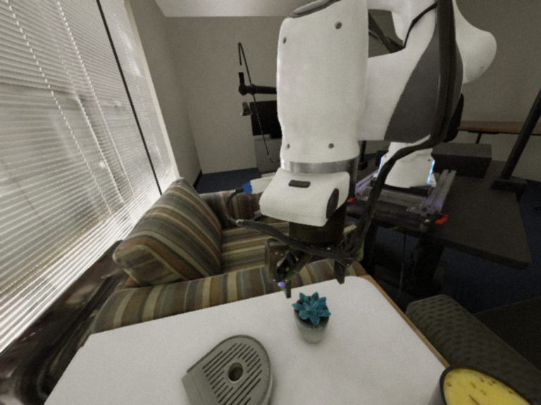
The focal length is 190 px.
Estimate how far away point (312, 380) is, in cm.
29.1
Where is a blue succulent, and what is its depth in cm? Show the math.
Pixel: (310, 306)
Edge pixels: (294, 319), (330, 312)
Apparent size = √((330 − 294)² + (319 − 312)²) = 37 px
Physical size ≈ 6.2 cm
Depth = focal length × physical size / apparent size = 190 × 6.2 / 37 = 31.8 cm
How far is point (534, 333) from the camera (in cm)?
53.1
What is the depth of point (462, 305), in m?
1.067
